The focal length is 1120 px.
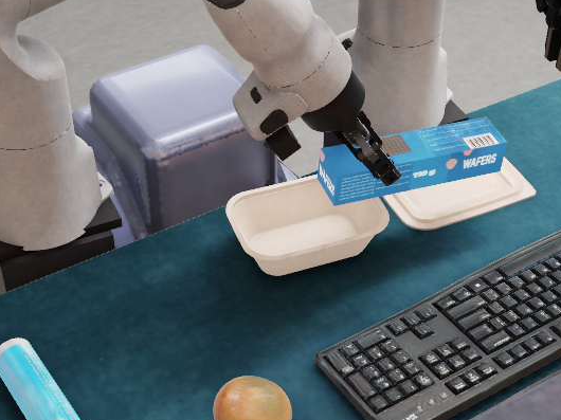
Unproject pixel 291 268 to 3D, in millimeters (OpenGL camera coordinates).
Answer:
(13, -68, -1312)

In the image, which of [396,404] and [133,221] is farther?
[133,221]

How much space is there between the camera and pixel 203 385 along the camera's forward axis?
47.09 inches

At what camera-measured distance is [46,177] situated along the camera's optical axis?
1.30 meters

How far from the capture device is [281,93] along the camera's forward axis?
113.5 cm

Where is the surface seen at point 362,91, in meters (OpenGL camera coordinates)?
(0.087, 0.125, -1.186)

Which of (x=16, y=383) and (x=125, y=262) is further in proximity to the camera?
(x=125, y=262)

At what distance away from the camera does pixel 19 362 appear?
116.3 centimetres

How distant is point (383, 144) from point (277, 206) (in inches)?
6.38

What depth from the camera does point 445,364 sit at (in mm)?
1189

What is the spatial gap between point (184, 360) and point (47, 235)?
0.815 ft

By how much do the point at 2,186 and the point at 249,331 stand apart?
33.4 cm

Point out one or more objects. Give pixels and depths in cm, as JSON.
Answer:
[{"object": "beige food container", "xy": [294, 240], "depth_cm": 136.7}, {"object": "round orange-brown fruit", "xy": [254, 413], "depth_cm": 109.4}, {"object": "black keyboard", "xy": [419, 354], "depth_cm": 120.6}]

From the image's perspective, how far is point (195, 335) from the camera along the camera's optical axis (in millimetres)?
1250

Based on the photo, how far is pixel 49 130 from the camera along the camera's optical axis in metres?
1.27

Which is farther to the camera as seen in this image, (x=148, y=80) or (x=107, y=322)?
(x=148, y=80)

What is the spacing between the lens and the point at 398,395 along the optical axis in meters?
1.16

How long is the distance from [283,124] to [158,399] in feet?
1.04
